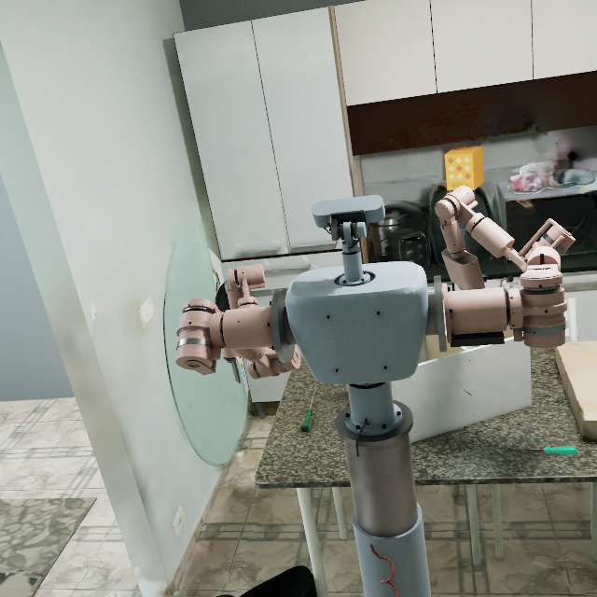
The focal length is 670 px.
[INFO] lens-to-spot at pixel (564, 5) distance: 272 cm
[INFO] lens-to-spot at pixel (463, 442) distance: 198 cm
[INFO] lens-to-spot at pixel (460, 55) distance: 286 cm
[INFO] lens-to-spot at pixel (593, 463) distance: 181 cm
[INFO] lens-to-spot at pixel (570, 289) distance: 298 cm
